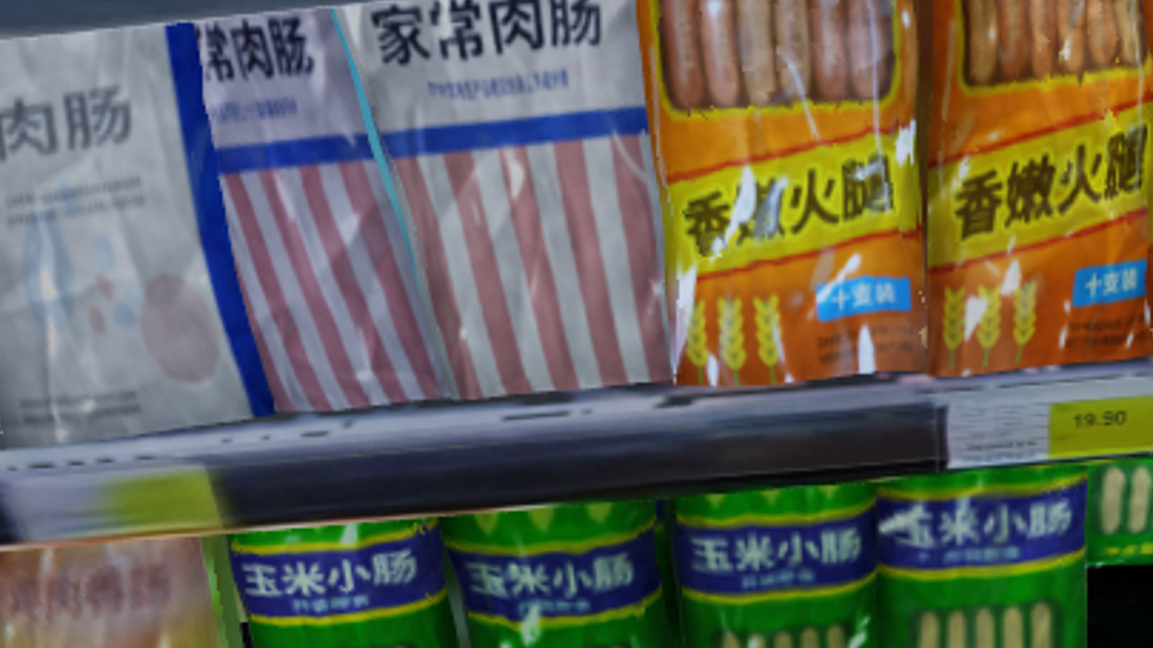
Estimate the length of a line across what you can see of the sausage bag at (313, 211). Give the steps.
Actual size ≈ 7.0 cm
Edge pixels: (229, 236), (384, 190)
Size in the image = sqrt((384 - 229)^2 + (236 - 190)^2) = 162 px
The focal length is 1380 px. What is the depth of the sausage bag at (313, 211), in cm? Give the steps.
Distance from the camera = focal length * actual size / size in the image = 1380 * 7.0 / 162 = 59.6 cm
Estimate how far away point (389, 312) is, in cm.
60.4
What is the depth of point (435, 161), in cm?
58.8
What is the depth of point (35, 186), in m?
0.57
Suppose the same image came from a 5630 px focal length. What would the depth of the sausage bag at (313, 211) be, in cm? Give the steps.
Distance from the camera = focal length * actual size / size in the image = 5630 * 7.0 / 162 = 243.3 cm
